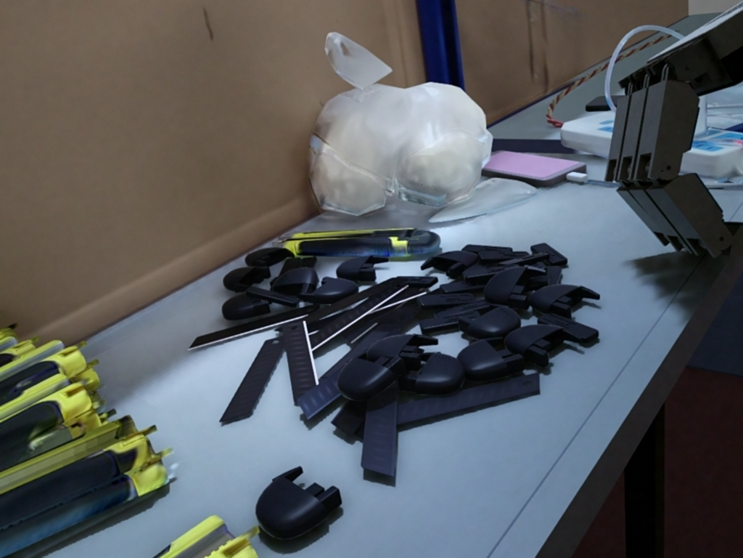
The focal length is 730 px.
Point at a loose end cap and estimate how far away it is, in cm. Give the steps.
Pixel: (294, 504)
Opposite edges: (266, 532), (315, 482)
Apparent size = √((315 - 266)² + (532 - 482)²) = 70 px
Actual size ≈ 3.2 cm
Distance = focal length × actual size / apparent size = 730 × 3.2 / 70 = 33.4 cm
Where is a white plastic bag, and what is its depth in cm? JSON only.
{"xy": [420, 160], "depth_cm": 67.9}
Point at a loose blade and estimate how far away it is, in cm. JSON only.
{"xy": [354, 312], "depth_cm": 51.5}
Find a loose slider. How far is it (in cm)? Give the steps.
Pixel: (252, 290)
Opposite edges: (245, 290), (299, 303)
Apparent size = √((299 - 245)² + (303 - 290)²) = 56 px
Actual size ≈ 4.3 cm
Distance = focal length × actual size / apparent size = 730 × 4.3 / 56 = 56.1 cm
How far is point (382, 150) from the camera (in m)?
0.676
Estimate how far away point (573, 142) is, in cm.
83.5
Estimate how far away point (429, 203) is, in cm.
70.9
